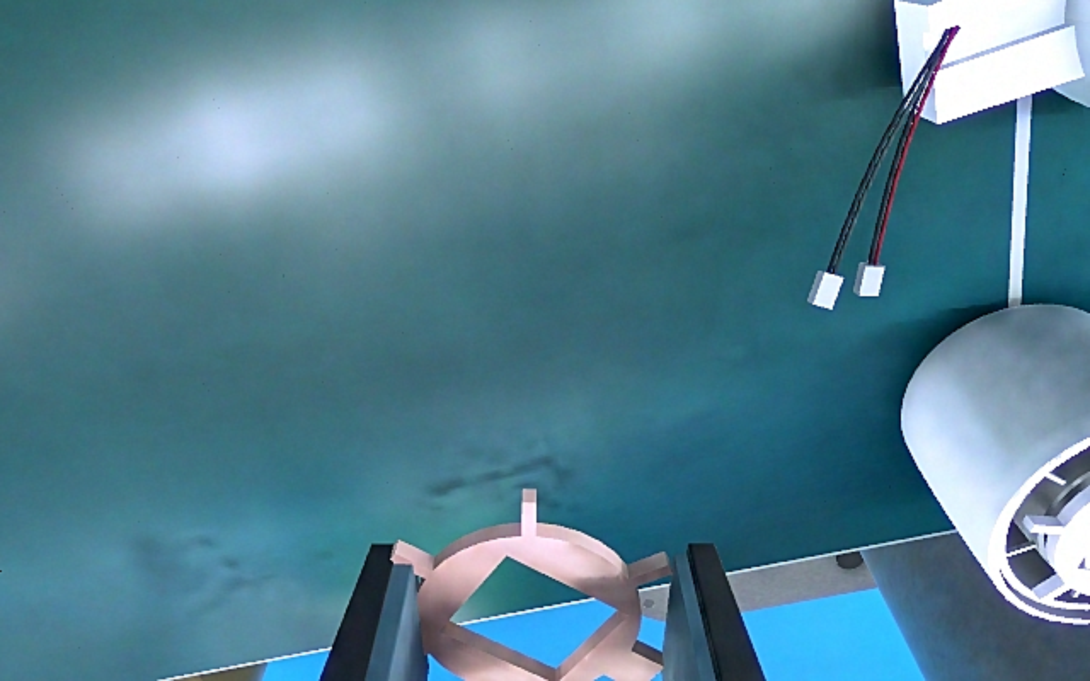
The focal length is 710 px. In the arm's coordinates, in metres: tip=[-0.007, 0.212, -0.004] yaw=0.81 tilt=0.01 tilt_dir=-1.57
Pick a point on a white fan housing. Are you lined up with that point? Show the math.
White fan housing: pixel (993, 46)
Where the gripper would land: (544, 357)
Gap right in the picture ≈ 0.083 m
Gap up in the picture ≈ 0.082 m
Picture right, in the arm's axes = (cos(yaw), sin(yaw)) = (cos(0.81), sin(0.81)) = (0.689, 0.724)
Picture up, in the arm's axes = (-sin(yaw), cos(yaw)) = (-0.724, 0.689)
Move = gap right · picture right + gap up · picture up = 0.083 · (0.689, 0.724) + 0.082 · (-0.724, 0.689) = (-0.002, 0.117) m
Goal = tip + move = (-0.007, 0.212) + (-0.002, 0.117) = (-0.009, 0.329) m
Length of the move = √((-0.002)² + 0.117²) = 0.117 m
Lined up (within 0.02 m)? 0.117 ≥ 0.02, so no
